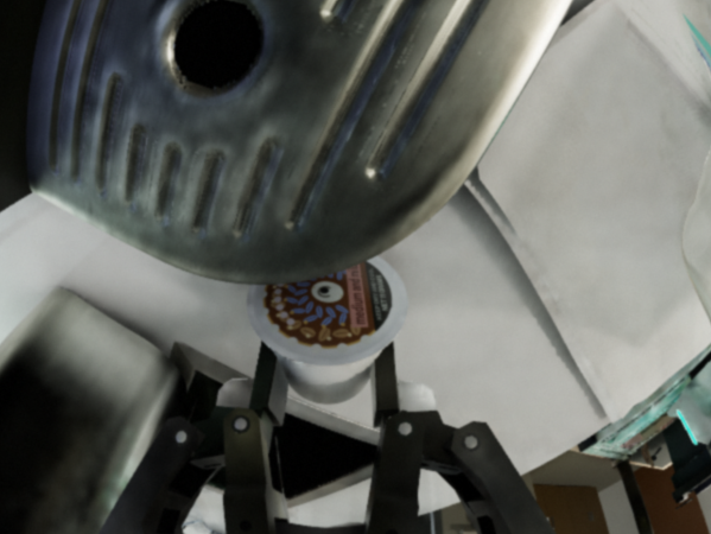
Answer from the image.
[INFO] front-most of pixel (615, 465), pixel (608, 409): Pixel (608, 409).
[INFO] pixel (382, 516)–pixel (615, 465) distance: 89.0cm.
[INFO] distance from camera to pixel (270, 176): 6.4cm.
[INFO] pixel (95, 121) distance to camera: 5.5cm.
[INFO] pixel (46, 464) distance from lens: 7.2cm.
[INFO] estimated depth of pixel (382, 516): 6.1cm.
